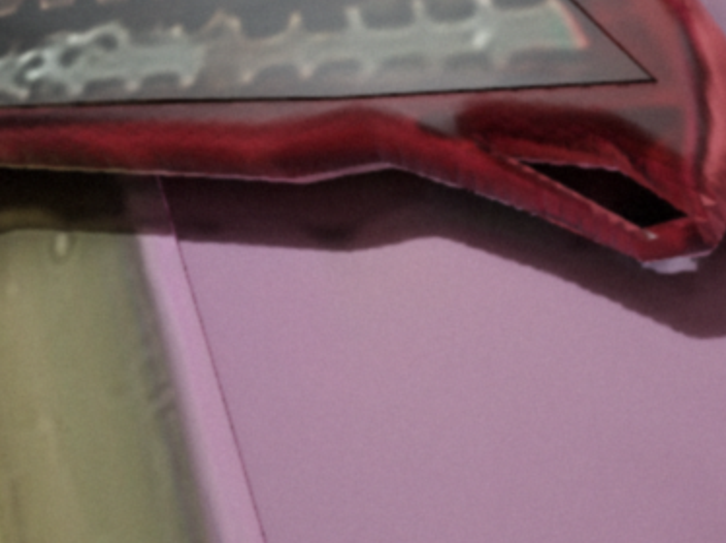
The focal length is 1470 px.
(1) Find the distance between the spot at pixel (422,485) and the red utility knife at (338,86). (Unit: inches) Number only.
Solution: 2.0
(2) How far from the camera would you say the red utility knife at (338,86) is? (Unit: inches) Number only.
Solution: 6.8
(3) If I'm looking through this camera, how far away is the spot at pixel (152,140)? (Unit: inches) Number only.
Solution: 7.2
(4) How far is it from the spot at pixel (152,140) over to the spot at pixel (383,478)? (Unit: inches) Number only.
Solution: 2.0
(5) what depth is the spot at pixel (383,478) at
(Unit: inches) Number only.
Solution: 7.2
(6) How far is the spot at pixel (649,311) from where the picture was taken? (Unit: inches) Number only.
Solution: 7.0
